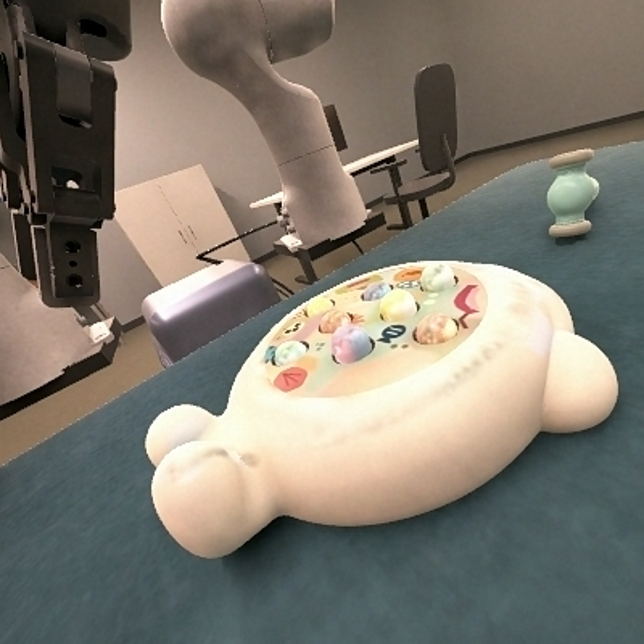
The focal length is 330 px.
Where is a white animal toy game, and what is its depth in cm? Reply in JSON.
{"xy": [356, 422], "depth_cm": 13.5}
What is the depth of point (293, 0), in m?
0.46
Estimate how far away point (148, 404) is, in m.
0.31
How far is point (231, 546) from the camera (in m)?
0.13
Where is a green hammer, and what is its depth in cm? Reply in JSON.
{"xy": [578, 184], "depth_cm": 29.2}
